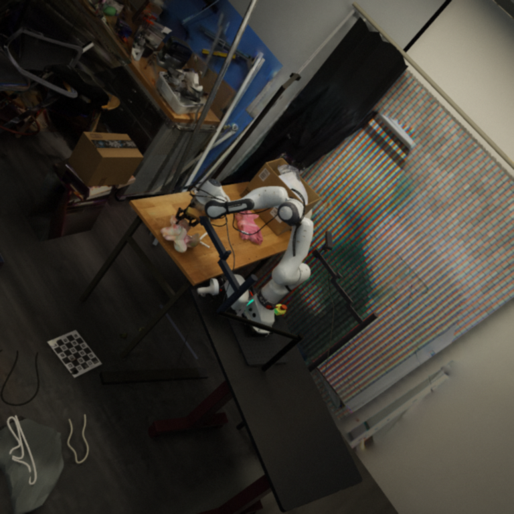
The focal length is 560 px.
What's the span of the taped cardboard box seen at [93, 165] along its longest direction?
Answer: At full length, the taped cardboard box seen at [93, 165] measures close to 45 centimetres.
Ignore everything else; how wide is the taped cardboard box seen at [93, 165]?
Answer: Edge to edge, the taped cardboard box seen at [93, 165] spans about 32 centimetres.
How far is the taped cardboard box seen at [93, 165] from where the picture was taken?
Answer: Relative to the camera, the taped cardboard box seen at [93, 165] sits at a depth of 333 centimetres.
